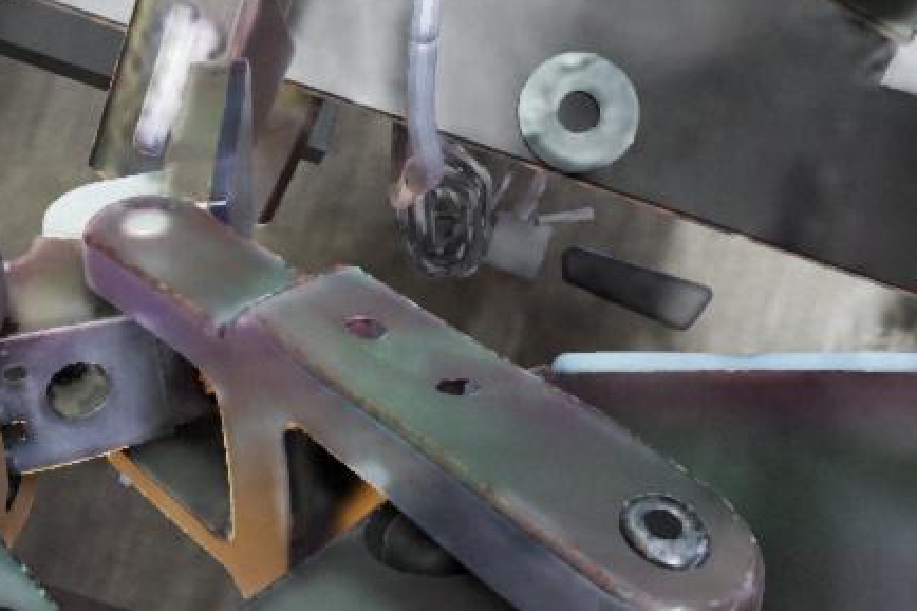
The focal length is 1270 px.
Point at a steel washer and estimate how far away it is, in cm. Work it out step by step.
Location: (563, 155)
Edges: (524, 139), (633, 85)
Apparent span = √((633 − 524)² + (139 − 85)²) = 122 px
Physical span ≈ 2.1 cm
Depth = focal length × physical span ÷ apparent span = 1270 × 2.1 ÷ 122 = 21.9 cm
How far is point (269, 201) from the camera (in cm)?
25.9
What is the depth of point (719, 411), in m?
0.092
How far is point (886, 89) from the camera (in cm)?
22.3
